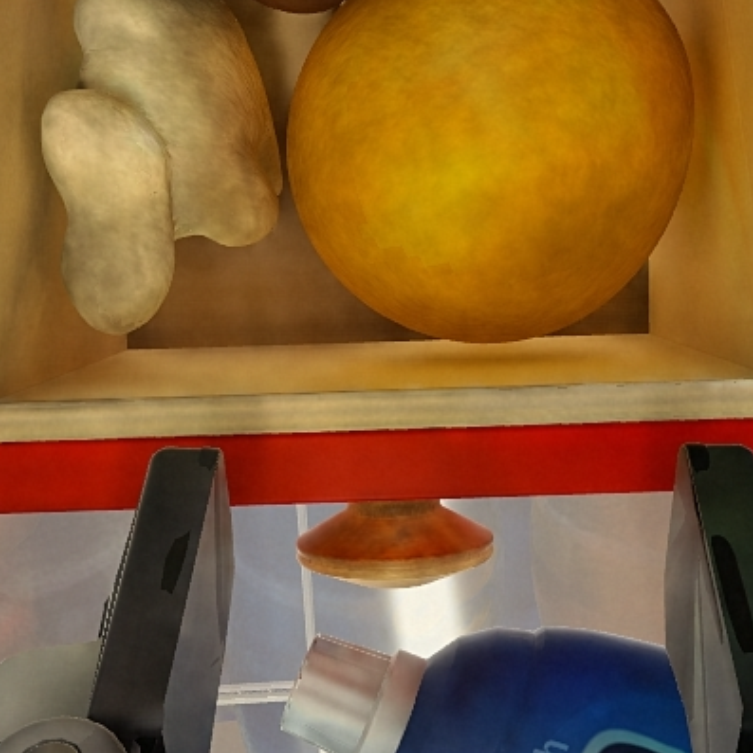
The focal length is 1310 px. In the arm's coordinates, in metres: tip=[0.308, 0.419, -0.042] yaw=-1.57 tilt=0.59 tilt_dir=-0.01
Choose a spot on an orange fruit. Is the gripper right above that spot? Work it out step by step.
Orange fruit: at (448, 133)
Spot straight below the gripper: (446, 464)
Error right in the picture ≈ 0.000 m
Error up in the picture ≈ 0.044 m
Picture right, in the arm's axes = (cos(yaw), sin(yaw)) = (cos(-1.57), sin(-1.57)) = (0.001, -1.000)
Picture up, in the arm's axes = (-sin(yaw), cos(yaw)) = (1.000, 0.001)
Move = error right · picture right + error up · picture up = 0.000 · (0.001, -1.000) + 0.044 · (1.000, 0.001) = (0.044, 0.000) m
Target = tip + move = (0.308, 0.419) + (0.044, 0.000) = (0.352, 0.419) m
Distance to move = √(0.044² + 0.000²) = 0.044 m
Lined up (within 0.02 m)? 0.044 ≥ 0.02, so no
